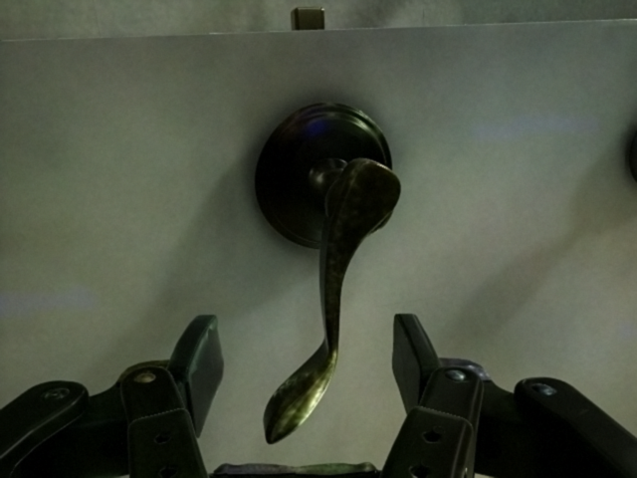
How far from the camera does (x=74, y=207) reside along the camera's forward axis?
7.77 inches

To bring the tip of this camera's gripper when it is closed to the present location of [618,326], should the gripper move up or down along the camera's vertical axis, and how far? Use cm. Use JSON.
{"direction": "down", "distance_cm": 2.4}

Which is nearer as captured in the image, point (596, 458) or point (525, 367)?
point (596, 458)

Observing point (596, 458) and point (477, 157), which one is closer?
point (596, 458)

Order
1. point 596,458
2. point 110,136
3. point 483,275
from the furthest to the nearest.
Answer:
1. point 483,275
2. point 110,136
3. point 596,458

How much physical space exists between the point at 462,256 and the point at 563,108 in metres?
0.091

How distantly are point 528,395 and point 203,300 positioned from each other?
161 millimetres

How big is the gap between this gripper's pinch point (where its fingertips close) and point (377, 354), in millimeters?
113

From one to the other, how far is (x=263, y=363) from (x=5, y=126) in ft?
0.519

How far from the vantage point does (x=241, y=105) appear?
0.654 ft

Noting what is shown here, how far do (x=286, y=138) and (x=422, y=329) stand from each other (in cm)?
10.1

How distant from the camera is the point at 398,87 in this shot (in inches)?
8.38

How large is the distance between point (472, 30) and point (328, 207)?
0.117m

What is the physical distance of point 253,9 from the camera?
315mm

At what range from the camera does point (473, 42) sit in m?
0.214

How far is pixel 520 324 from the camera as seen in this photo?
0.280 m

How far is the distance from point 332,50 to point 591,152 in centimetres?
15.4

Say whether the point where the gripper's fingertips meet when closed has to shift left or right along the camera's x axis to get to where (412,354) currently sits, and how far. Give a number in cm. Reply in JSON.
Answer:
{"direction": "right", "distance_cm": 3.0}

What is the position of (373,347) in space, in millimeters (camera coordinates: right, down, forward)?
(31, 61, 259)

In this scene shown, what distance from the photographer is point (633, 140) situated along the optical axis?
24.8cm

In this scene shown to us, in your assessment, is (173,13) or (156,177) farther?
(173,13)

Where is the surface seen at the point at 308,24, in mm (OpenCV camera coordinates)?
(-5, -97, 210)

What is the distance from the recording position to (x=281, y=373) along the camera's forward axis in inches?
9.87

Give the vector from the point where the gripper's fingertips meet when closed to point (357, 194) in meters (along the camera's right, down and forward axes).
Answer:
(0.018, -0.048, 0.002)

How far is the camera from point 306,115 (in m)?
0.199

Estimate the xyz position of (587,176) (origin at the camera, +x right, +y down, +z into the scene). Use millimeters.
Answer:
(148, -34, 255)

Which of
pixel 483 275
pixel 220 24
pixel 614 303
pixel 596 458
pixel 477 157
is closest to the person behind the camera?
pixel 596 458
